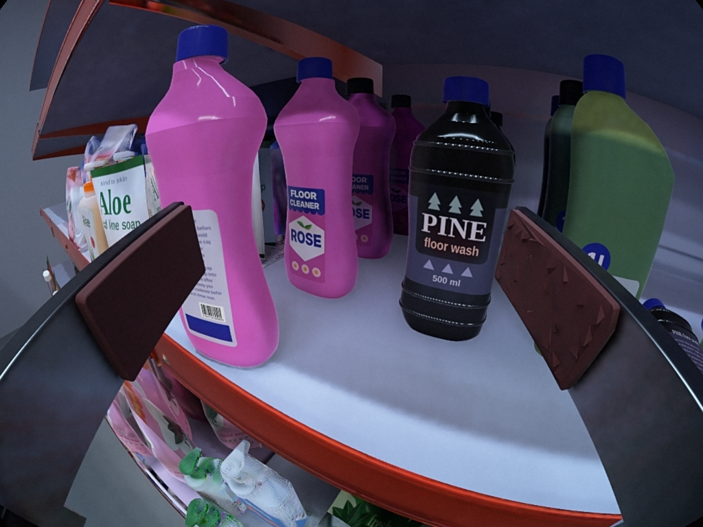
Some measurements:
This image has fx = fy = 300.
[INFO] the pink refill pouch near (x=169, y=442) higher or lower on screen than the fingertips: lower
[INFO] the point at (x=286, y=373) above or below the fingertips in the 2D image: below
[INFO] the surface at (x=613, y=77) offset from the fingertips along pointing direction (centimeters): 8.3
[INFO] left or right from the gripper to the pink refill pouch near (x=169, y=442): left
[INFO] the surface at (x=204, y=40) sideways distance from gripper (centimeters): left: 7.8
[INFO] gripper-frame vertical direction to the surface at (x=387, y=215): down
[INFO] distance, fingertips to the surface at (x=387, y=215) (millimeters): 278
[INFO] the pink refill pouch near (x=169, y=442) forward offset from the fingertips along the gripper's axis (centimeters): 6.2
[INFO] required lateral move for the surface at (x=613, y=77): right
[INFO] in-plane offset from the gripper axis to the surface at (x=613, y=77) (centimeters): right: 16.0 and up: 7.7
